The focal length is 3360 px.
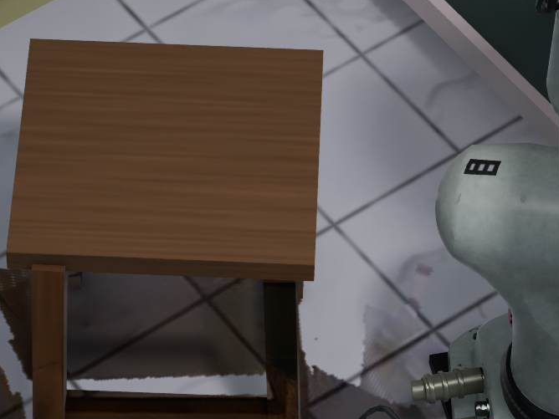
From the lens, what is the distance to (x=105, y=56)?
2.848m

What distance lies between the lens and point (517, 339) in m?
2.771

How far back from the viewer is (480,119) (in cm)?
320.4

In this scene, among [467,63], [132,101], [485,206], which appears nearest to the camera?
[485,206]

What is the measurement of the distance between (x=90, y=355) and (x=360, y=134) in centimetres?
36.0

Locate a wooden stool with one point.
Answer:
(183, 140)

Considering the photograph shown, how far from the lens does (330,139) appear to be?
3.185 meters

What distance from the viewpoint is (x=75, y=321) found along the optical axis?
10.000ft

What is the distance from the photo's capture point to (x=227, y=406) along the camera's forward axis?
2.898 meters

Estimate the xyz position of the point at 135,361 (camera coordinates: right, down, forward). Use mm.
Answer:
(-129, 137, 3021)

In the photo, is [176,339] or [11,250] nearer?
[11,250]

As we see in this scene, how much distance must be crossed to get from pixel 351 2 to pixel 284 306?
23.44 inches

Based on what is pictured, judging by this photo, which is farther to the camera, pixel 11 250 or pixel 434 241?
pixel 434 241

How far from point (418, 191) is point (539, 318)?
0.468 meters

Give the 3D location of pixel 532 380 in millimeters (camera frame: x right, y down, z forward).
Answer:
(209, 142, 2781)

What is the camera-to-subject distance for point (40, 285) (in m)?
2.740

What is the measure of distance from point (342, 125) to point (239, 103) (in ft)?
1.276

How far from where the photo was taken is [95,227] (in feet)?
8.970
